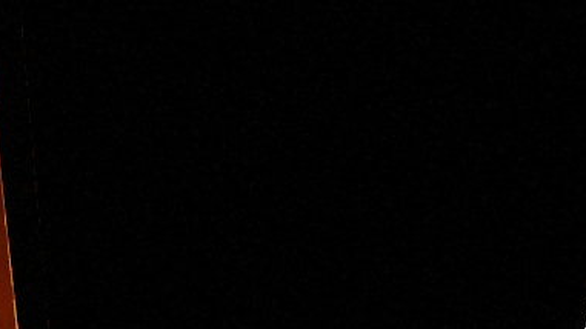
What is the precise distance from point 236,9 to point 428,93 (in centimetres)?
13.0

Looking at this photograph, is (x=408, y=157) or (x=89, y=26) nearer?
(x=89, y=26)

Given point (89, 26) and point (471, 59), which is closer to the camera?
point (89, 26)

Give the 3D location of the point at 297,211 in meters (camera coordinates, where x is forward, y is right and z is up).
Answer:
(0.855, 0.003, -0.029)

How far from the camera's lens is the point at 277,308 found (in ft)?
2.96

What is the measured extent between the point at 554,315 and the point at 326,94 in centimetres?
25.8

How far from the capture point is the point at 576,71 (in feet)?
2.71

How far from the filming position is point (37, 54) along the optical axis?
2.483ft

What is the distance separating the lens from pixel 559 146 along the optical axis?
86.0 centimetres

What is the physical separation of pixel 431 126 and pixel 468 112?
0.076 feet

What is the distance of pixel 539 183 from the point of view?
0.88 meters

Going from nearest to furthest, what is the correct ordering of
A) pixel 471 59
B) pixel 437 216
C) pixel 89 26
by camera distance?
1. pixel 89 26
2. pixel 471 59
3. pixel 437 216

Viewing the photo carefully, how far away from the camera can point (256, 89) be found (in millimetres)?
795

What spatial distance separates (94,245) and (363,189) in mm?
166

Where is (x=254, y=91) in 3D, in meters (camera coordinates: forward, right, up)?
(0.796, -0.022, 0.041)

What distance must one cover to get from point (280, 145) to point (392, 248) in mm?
115

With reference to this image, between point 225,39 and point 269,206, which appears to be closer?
point 225,39

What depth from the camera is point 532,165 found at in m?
0.86

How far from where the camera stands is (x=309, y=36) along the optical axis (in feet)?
2.56

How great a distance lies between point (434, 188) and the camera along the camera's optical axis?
0.86 metres

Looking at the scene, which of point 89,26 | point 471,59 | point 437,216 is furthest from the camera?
point 437,216

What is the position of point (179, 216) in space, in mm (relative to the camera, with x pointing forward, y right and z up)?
(841, -68, -31)

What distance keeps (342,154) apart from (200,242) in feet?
0.34
